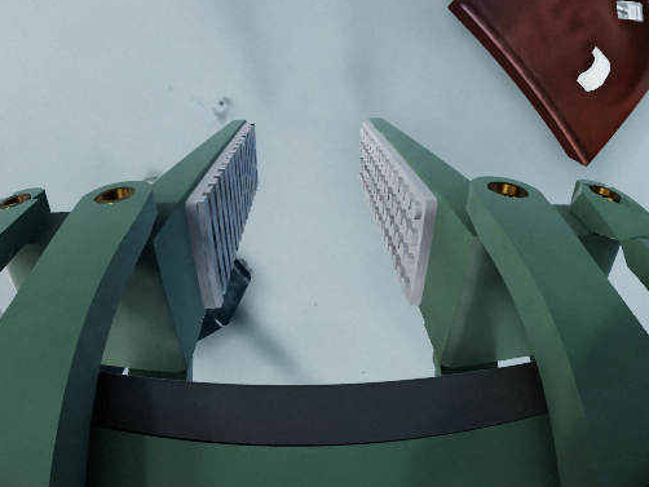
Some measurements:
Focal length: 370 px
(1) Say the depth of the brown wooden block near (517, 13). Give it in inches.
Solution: 4.6 in
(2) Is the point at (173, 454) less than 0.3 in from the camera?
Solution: no
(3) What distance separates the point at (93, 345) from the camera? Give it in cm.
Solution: 2.3 cm
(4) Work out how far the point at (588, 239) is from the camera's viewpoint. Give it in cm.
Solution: 4.5 cm
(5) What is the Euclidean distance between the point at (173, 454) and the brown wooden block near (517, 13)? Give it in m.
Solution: 0.169 m
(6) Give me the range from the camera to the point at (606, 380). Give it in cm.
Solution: 1.8 cm
